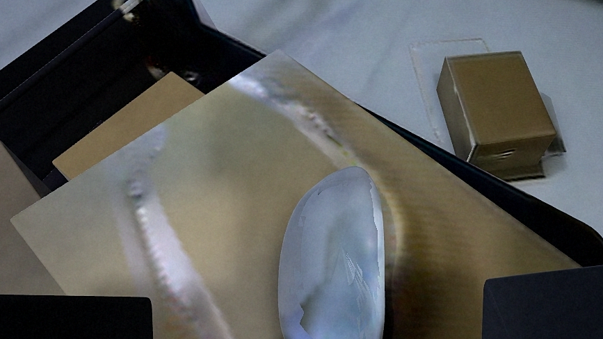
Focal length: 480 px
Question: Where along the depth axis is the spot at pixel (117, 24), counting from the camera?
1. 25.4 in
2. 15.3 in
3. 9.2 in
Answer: 1

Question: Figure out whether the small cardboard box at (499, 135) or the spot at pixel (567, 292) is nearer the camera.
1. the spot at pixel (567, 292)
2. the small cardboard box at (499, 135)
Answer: 1

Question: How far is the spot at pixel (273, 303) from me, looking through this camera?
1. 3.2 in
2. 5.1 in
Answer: 2

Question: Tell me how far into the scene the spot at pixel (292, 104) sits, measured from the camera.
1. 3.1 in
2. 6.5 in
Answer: 2

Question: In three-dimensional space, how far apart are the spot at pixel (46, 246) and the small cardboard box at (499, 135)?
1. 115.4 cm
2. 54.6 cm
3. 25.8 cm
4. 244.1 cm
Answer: 2

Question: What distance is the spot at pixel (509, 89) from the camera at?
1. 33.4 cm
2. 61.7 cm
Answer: 2

